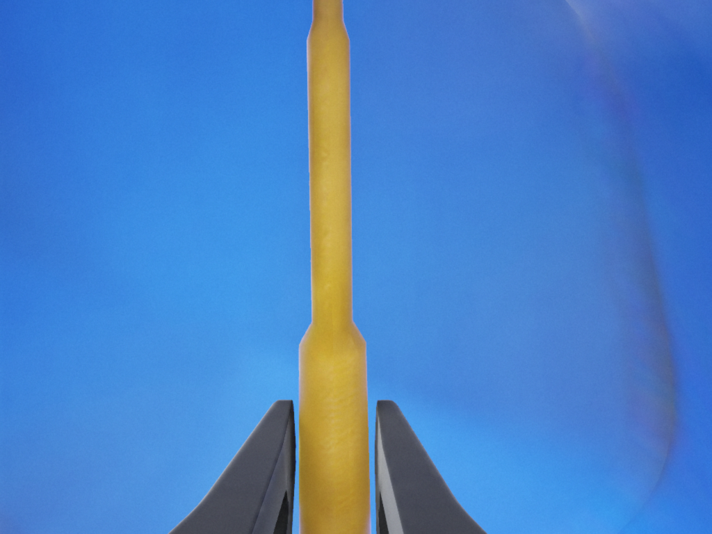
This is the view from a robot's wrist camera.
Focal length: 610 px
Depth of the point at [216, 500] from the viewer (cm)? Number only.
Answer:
7.3
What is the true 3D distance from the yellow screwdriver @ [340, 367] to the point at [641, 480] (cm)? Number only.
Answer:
11.2
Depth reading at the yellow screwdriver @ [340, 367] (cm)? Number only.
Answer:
9.2
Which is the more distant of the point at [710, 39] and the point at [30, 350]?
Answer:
point at [30, 350]
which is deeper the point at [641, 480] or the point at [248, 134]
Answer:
point at [641, 480]
